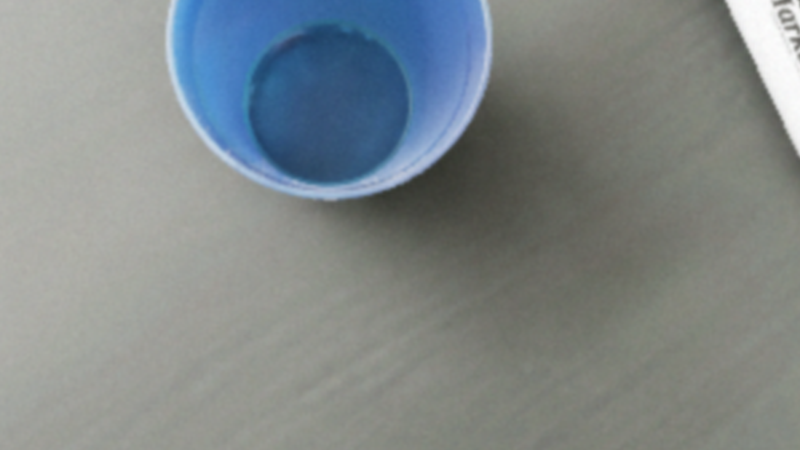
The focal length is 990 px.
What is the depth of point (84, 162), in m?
0.296
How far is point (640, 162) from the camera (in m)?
0.311
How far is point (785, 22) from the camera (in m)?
0.307
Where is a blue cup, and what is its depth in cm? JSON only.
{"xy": [357, 100], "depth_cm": 30.4}
